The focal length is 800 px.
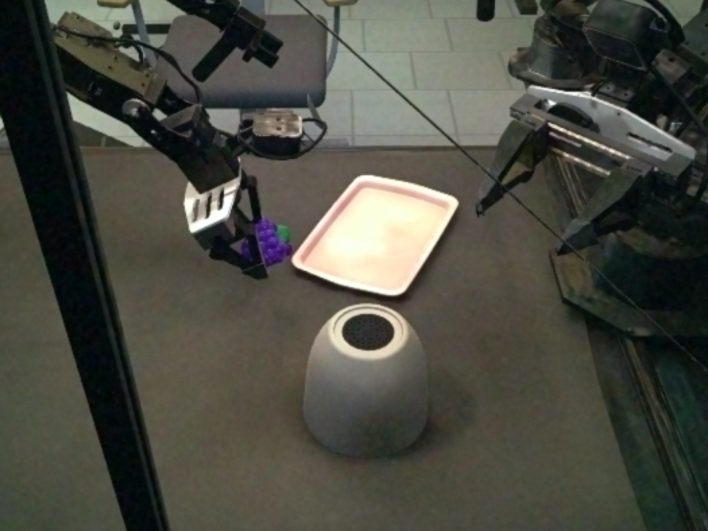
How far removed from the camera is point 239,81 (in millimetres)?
2017

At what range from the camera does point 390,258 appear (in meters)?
0.985

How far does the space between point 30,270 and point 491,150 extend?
25.93 inches

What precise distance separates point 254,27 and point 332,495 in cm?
77.8

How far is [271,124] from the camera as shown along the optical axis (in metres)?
0.784

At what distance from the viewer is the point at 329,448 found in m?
0.766

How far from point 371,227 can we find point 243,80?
3.667 ft

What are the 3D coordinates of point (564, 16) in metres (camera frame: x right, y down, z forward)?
(0.317, -0.375, 1.218)

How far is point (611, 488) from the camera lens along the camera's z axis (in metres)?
0.738

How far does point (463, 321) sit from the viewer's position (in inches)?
35.64

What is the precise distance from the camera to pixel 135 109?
732 millimetres

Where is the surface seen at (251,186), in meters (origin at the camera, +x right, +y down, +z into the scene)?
(-0.112, -0.086, 0.869)

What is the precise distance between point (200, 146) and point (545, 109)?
324mm

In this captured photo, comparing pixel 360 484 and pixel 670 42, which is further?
pixel 360 484

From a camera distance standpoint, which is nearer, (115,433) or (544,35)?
(115,433)

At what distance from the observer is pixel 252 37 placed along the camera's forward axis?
4.085 feet

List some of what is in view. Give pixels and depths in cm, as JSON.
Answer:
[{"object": "grey rounded container", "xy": [389, 364], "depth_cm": 71.2}, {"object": "pale pink rectangular tray", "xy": [375, 248], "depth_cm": 99.9}]
